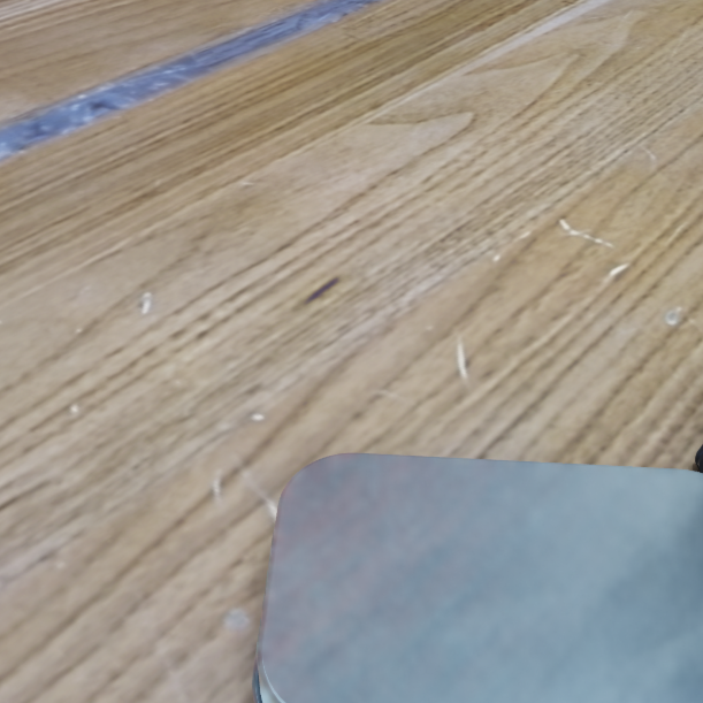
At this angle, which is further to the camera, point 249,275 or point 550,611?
point 249,275

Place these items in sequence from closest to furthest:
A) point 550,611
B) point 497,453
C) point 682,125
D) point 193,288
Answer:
point 550,611, point 497,453, point 193,288, point 682,125

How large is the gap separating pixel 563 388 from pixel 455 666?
0.100m

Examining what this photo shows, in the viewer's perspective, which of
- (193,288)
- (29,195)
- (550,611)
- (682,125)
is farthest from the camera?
(682,125)

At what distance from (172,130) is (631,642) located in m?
0.243

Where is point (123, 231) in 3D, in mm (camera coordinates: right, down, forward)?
(-69, -36, 288)

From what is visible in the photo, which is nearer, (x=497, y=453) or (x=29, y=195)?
(x=497, y=453)

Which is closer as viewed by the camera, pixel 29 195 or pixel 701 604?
pixel 701 604

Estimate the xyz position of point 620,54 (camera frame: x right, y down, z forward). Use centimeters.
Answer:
(11.1, -12.3, 38.9)

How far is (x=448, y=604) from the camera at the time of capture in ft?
0.545

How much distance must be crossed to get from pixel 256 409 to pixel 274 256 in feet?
0.209

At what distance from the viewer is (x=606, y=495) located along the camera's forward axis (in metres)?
0.185

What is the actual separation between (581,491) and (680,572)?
0.024 meters

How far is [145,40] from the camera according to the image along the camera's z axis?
1.275ft

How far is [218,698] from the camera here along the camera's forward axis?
0.176 metres

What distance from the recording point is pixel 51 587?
0.193 metres

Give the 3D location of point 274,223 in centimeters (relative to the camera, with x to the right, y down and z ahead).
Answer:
(-2.4, -4.0, 29.3)

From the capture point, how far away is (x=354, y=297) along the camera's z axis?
266 millimetres

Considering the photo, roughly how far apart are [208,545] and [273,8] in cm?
28.8

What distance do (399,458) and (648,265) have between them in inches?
5.02

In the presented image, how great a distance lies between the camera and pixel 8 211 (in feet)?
0.968

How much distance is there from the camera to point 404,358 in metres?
0.247

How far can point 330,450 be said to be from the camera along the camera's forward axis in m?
0.223
